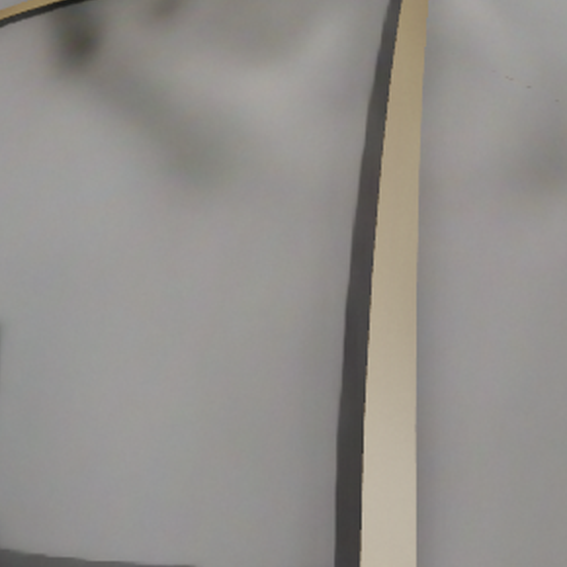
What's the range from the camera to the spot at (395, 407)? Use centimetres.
10.7 centimetres

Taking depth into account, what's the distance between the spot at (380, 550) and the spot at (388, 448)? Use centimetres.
2.0 centimetres

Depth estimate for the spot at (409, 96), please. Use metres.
0.142 metres

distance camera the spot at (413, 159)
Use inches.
5.2 inches

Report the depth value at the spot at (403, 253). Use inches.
4.8 inches

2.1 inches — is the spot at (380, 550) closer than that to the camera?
no

